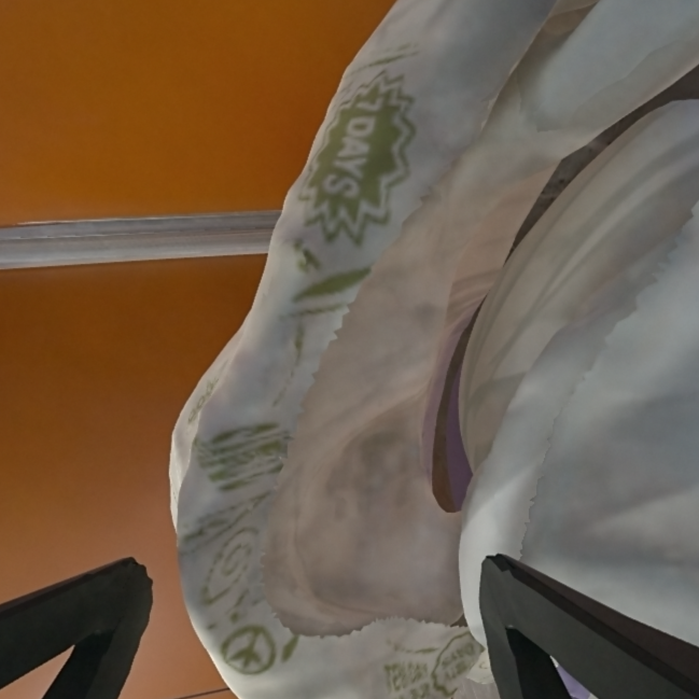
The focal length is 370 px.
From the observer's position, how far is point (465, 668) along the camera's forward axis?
101mm

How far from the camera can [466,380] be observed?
22.2 centimetres

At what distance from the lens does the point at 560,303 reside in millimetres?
143

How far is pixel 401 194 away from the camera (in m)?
0.078

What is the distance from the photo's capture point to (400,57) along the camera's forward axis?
0.305 feet

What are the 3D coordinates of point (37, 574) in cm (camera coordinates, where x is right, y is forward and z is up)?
(-40.7, 42.6, -29.9)

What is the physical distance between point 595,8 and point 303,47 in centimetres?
32.8

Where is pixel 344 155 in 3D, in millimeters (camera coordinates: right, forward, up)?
(-1, 82, 35)

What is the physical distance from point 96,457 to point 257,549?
51.6 centimetres

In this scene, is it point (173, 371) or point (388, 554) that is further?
point (173, 371)

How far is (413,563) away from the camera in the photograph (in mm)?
120

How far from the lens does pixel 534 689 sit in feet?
0.179

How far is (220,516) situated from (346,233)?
0.197 feet

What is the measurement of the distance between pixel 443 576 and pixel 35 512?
0.567 m

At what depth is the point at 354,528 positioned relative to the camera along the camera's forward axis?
13.0 cm

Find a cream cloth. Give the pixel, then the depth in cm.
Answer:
(274, 541), 10.0 cm

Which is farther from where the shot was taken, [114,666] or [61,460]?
[61,460]

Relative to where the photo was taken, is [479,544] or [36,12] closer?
[479,544]
